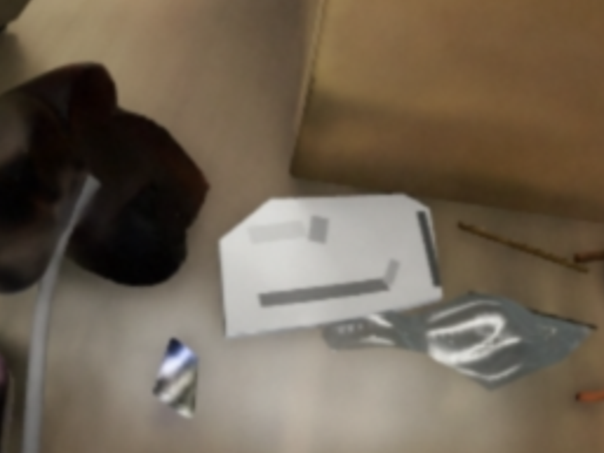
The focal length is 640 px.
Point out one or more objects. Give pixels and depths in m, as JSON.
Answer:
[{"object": "crumpled plastic packaging", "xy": [499, 336], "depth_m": 0.191}, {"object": "small card", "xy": [304, 278], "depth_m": 0.200}]

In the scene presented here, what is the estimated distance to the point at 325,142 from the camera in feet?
0.698

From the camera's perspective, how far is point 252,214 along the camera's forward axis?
0.210 metres

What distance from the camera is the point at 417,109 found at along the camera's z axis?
19.9 cm

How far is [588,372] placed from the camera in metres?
0.203

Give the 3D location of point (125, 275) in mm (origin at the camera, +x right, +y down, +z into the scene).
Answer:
(-52, 15, 186)

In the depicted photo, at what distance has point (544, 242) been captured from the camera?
23.4cm

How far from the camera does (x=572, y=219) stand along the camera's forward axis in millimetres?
245

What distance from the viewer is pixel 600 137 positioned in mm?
205

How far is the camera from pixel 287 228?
0.210m

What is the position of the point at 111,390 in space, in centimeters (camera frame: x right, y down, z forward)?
(-5.1, 4.7, 16.8)
